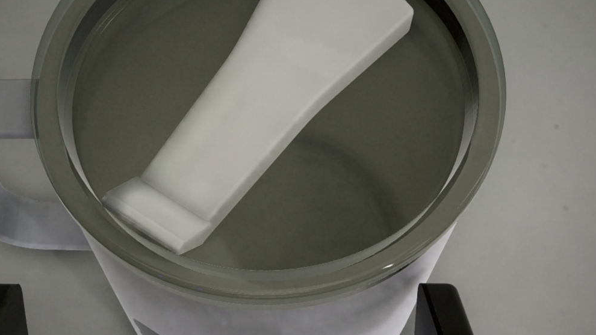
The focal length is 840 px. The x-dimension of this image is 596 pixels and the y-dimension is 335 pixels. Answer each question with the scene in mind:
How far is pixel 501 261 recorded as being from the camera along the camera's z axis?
25.4cm

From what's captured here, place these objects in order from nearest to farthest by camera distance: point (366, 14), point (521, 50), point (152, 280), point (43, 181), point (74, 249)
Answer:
point (152, 280)
point (366, 14)
point (74, 249)
point (43, 181)
point (521, 50)

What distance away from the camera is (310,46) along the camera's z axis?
0.547 feet

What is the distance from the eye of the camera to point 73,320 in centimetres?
24.3

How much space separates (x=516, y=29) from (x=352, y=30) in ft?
0.46

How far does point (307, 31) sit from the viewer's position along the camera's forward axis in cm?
16.8

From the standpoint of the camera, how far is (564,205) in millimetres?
263

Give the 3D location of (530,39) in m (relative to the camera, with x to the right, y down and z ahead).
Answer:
(0.080, -0.044, 0.291)

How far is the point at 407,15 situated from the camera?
0.560 feet

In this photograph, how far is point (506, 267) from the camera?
0.25m

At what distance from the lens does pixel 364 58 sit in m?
0.17

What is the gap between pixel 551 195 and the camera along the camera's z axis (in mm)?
265

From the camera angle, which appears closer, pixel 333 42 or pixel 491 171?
pixel 333 42

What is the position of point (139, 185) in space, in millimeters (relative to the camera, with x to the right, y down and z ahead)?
(-29, 3, 151)

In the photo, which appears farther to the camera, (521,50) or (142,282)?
(521,50)

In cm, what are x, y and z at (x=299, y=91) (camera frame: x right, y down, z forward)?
(0.0, -1.5, 16.2)

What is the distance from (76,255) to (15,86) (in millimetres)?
92

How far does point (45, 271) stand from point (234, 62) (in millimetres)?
119

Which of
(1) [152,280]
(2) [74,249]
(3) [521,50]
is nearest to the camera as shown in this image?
(1) [152,280]

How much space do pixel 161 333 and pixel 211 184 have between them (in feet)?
0.17

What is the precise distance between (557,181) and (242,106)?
14.2 centimetres

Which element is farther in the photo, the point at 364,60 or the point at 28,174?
the point at 28,174
